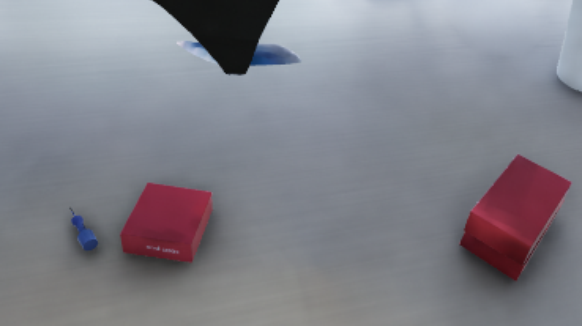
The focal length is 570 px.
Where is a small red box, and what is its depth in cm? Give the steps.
Pixel: (167, 224)
Edge pixels: (129, 216), (204, 227)
Size in pixels = √((204 - 129)² + (227 - 216)²) = 76 px
True size ≈ 4.3 cm
Distance = focal length × true size / size in pixels = 570 × 4.3 / 76 = 32.2 cm
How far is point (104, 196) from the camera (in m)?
0.356
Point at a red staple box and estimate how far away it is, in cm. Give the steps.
Pixel: (522, 203)
Edge pixels: (489, 188), (547, 225)
Size in pixels = √((547 - 489)² + (225 - 188)²) = 69 px
True size ≈ 4.0 cm
Distance = focal length × true size / size in pixels = 570 × 4.0 / 69 = 33.0 cm
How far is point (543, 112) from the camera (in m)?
0.490
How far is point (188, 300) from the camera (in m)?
0.307
